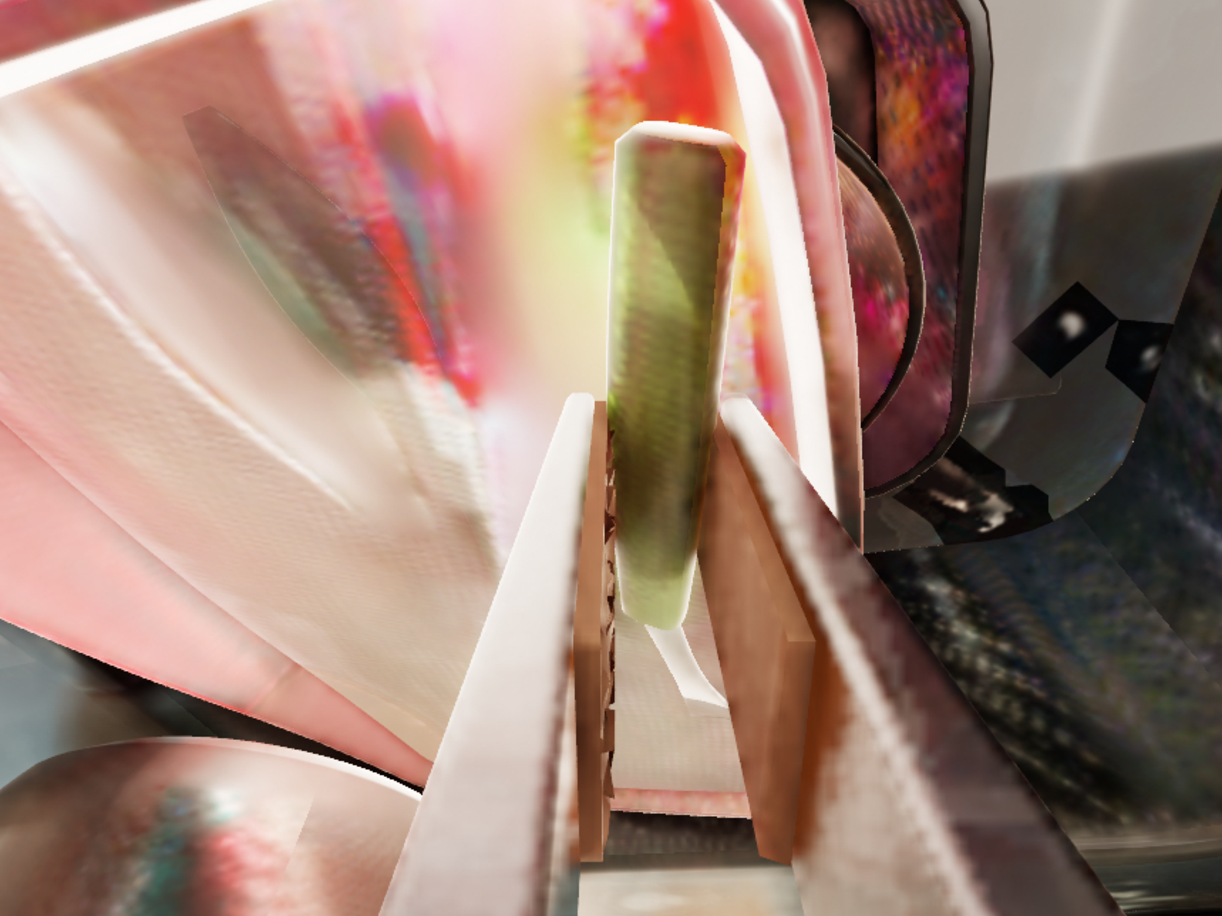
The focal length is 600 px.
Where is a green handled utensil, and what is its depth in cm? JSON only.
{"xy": [652, 270], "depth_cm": 6.4}
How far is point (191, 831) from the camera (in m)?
0.119
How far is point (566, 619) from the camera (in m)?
0.044
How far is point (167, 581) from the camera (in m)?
0.132
